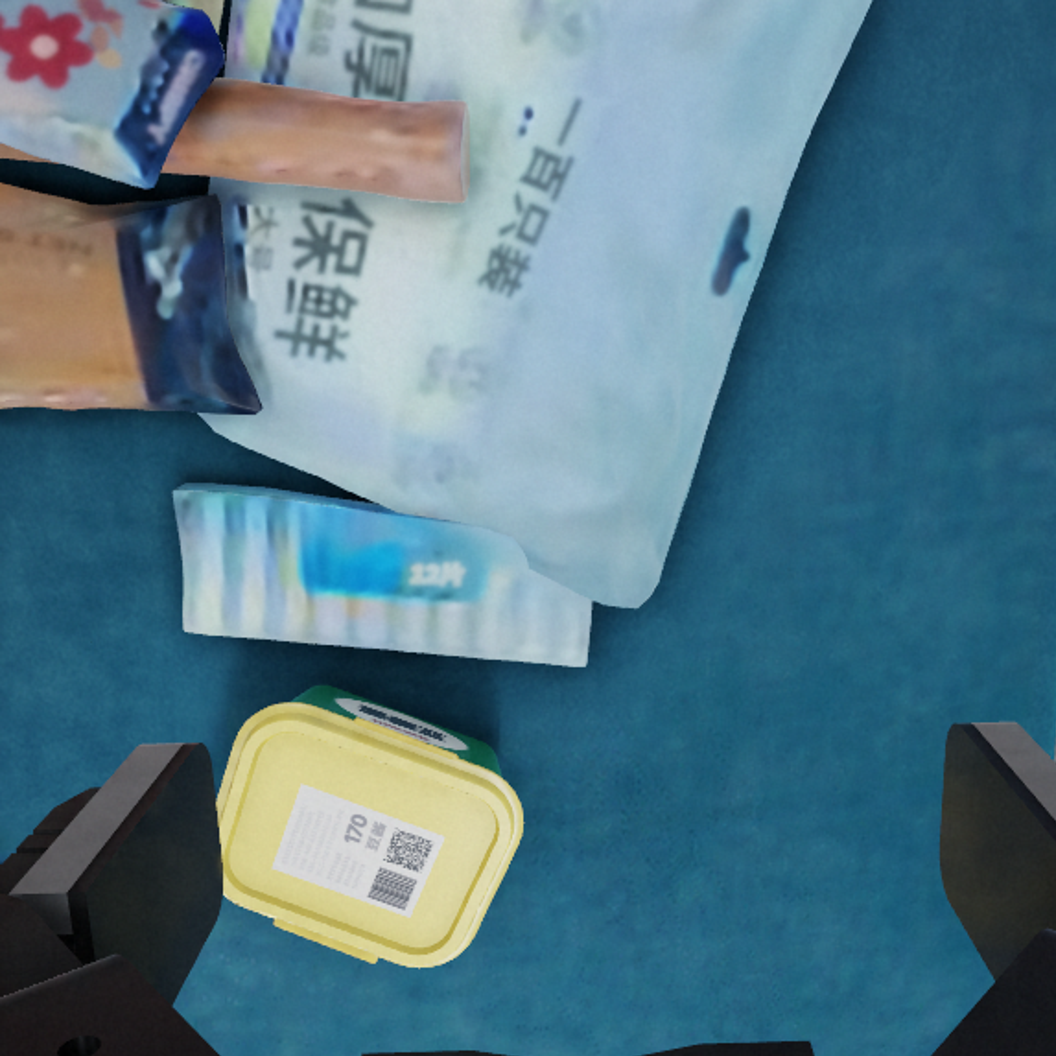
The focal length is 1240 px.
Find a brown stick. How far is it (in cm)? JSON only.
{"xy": [269, 115], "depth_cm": 36.6}
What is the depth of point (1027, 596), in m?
0.447
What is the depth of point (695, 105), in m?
0.383
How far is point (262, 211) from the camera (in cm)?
39.9
